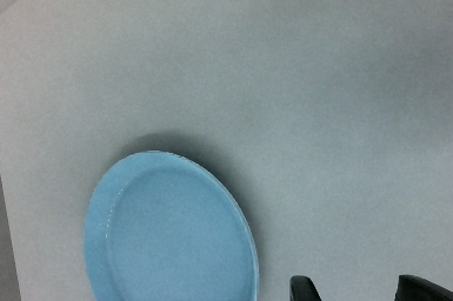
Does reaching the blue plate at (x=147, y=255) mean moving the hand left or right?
Left
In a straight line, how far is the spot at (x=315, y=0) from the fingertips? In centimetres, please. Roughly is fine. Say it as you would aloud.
Eighteen centimetres
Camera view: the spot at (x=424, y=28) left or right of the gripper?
Right
